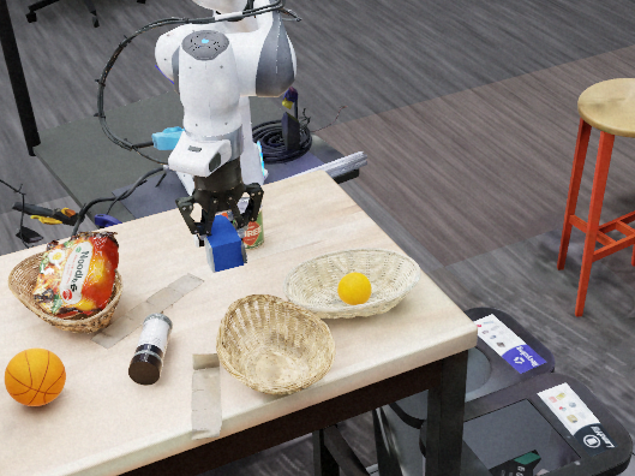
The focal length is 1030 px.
Query: What's the distance to the noodle packet at 90,286 from the camera position? No need to be exact.
Result: ~6 feet
Query: What's the as-the-crow-flies distance from the noodle packet at 90,286 to the stool at 625,111? No need to be exact.
Result: ~6 feet
Query: Looking at this photo, what's the depth of the point at 245,112? No need to be exact.
Result: ~7 feet
Query: Would you say the cardboard strip at 133,323 sits under 4.1 feet away from the camera? Answer yes or no.
Result: no
Query: What's the distance from my viewpoint to the stool at 625,111? No need to be exact.
Result: ~10 feet
